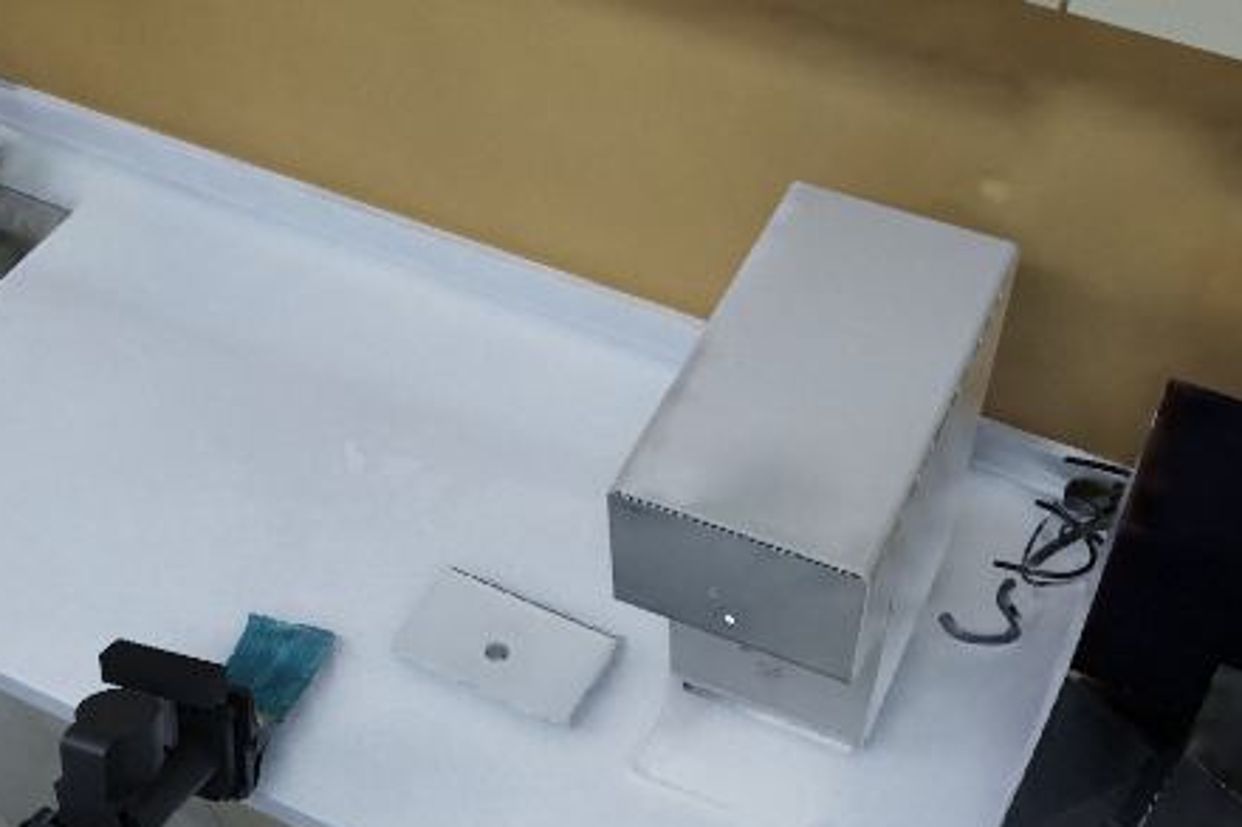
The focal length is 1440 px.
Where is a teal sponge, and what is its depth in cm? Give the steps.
Pixel: (275, 684)
Edges: (234, 646), (310, 682)
Span in pixels = sqrt((310 - 234)**2 + (682 - 646)**2) = 84 px
True span ~ 7.8 cm
Distance = focal length * true span / span in pixels = 1440 * 7.8 / 84 = 133.7 cm
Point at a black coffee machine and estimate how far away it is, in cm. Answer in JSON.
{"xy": [1234, 729], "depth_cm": 87.0}
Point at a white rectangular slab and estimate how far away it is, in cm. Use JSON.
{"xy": [515, 667], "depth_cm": 125.9}
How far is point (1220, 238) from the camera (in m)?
1.133
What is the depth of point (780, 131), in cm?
124.0
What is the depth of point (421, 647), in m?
1.270
